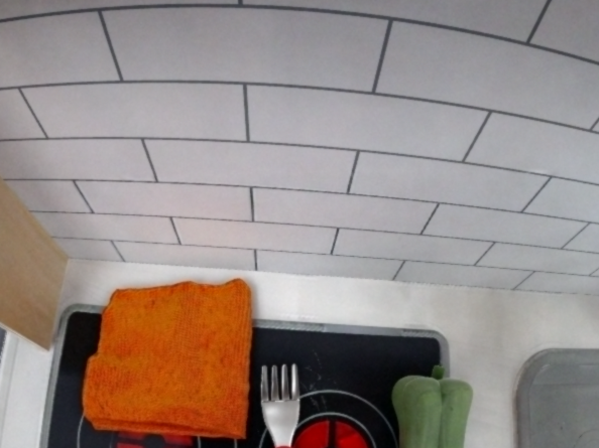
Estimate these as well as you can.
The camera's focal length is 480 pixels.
Pixel (51, 189) lies at roughly 0.251m from the camera.
The picture puts pixel (245, 246) at a depth of 0.306m.
The depth at the green toy bell pepper near (432, 419) is 0.251m.
